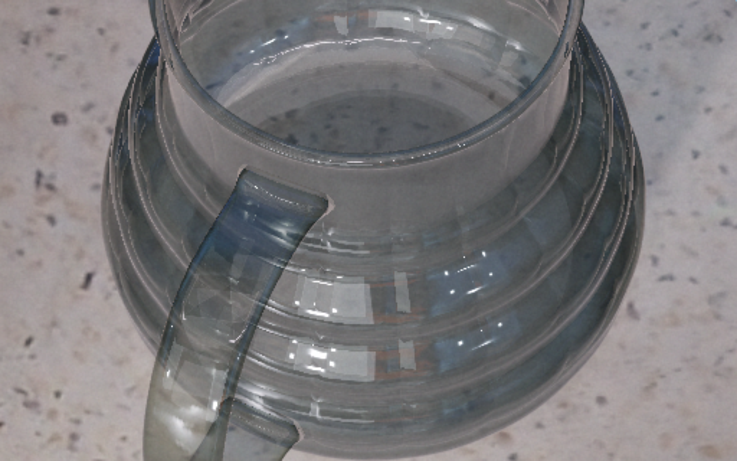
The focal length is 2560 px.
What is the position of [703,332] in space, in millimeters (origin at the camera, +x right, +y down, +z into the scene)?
(67, 20, 515)

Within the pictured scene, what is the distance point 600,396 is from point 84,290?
0.352 ft

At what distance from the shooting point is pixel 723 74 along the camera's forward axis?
54.5 centimetres

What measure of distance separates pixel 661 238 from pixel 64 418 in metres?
0.127

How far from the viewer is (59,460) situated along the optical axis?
0.504 metres

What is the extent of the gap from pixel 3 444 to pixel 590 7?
15.8cm

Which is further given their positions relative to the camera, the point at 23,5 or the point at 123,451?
the point at 23,5

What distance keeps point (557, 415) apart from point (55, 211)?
0.113m

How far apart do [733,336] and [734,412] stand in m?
0.017

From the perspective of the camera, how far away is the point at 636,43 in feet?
1.802

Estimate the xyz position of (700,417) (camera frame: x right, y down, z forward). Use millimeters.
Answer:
(66, 37, 506)

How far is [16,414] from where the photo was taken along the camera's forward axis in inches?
20.05

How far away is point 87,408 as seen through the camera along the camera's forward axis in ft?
1.672

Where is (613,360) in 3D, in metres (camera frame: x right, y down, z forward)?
(0.049, 0.026, 0.513)

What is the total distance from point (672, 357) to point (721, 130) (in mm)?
55

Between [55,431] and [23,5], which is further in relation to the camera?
[23,5]

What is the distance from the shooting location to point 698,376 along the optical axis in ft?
1.675

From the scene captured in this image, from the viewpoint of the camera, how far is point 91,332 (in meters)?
0.518

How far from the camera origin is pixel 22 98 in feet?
1.789

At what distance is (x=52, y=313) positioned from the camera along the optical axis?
20.48 inches
